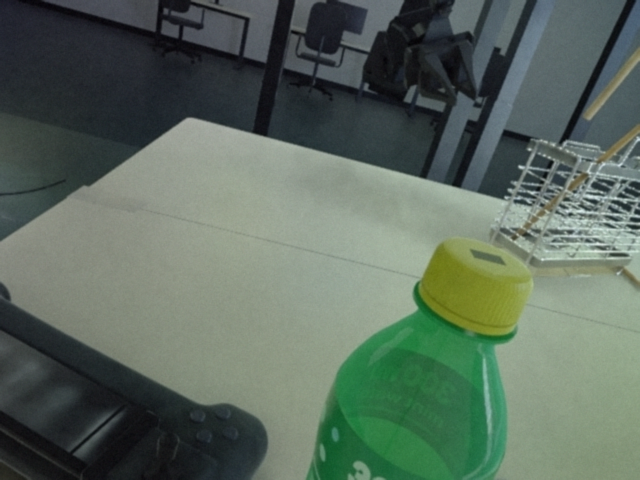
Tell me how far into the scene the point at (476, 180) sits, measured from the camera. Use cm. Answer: 123.8cm.
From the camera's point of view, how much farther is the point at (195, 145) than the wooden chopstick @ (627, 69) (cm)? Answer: 20.7cm.
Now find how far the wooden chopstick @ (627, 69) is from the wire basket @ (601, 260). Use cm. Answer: 23.0cm.
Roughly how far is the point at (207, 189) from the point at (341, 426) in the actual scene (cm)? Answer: 44.5cm.
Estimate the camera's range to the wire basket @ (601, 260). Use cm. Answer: 59.5cm.
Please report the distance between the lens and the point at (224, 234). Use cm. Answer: 46.8cm.
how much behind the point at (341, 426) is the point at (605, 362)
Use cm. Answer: 28.5cm.
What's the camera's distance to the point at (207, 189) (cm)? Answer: 55.9cm.
